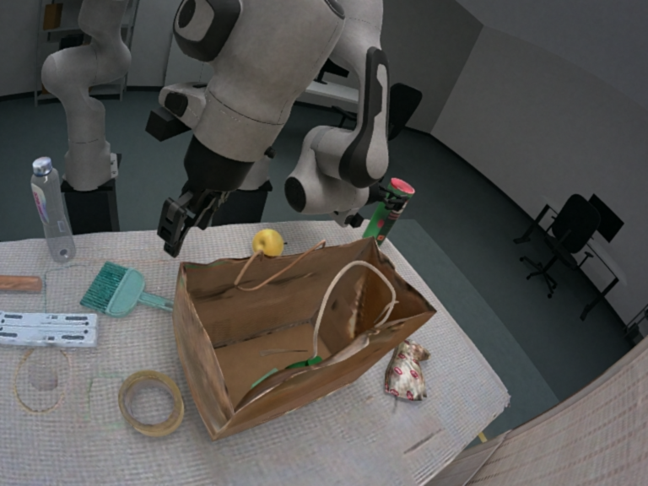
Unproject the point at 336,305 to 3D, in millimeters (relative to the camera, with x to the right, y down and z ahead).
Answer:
(23, 116, 544)

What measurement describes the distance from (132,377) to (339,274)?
38.2cm

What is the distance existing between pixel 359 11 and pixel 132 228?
1.672 m

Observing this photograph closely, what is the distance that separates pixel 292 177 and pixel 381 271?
242mm

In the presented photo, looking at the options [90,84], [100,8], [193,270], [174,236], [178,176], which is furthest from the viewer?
[178,176]

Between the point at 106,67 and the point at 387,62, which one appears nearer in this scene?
the point at 387,62

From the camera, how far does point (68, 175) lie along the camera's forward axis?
0.610m

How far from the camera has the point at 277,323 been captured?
1.797 ft

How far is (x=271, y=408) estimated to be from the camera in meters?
0.323

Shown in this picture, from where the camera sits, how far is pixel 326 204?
0.570m

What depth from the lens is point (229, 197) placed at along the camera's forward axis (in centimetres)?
88.3

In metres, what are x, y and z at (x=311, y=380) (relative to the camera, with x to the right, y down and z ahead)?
(-0.014, 0.162, 0.325)

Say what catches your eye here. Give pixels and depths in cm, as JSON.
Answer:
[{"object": "small teal brush", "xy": [116, 304], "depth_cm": 46.3}, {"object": "brown stick", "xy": [36, 284], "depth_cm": 38.7}, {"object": "folded laptop stand", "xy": [17, 329], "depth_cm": 31.7}, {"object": "crumpled packet", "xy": [408, 358], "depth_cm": 57.9}, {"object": "brown paper bag", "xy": [312, 298], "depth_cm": 54.0}, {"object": "clear water bottle", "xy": [45, 187], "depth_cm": 36.1}]

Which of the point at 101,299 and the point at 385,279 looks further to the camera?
the point at 101,299

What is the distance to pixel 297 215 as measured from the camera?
218.9 centimetres

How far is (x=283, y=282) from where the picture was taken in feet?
1.420

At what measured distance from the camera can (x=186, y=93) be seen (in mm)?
240

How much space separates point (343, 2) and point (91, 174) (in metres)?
0.745
